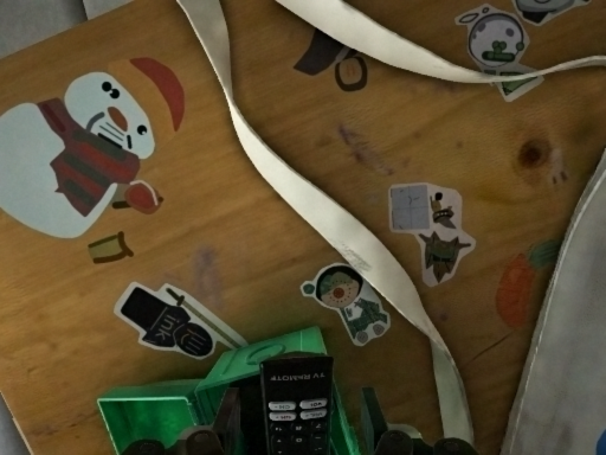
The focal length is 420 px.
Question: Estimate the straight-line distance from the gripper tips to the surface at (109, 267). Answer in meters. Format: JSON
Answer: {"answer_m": 0.160}

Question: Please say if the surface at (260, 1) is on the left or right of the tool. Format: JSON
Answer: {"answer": "left"}

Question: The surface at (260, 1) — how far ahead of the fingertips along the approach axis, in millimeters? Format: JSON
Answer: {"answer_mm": 82}

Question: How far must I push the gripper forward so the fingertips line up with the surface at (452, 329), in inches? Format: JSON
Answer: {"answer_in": 3.2}

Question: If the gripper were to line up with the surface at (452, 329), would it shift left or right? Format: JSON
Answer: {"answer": "right"}

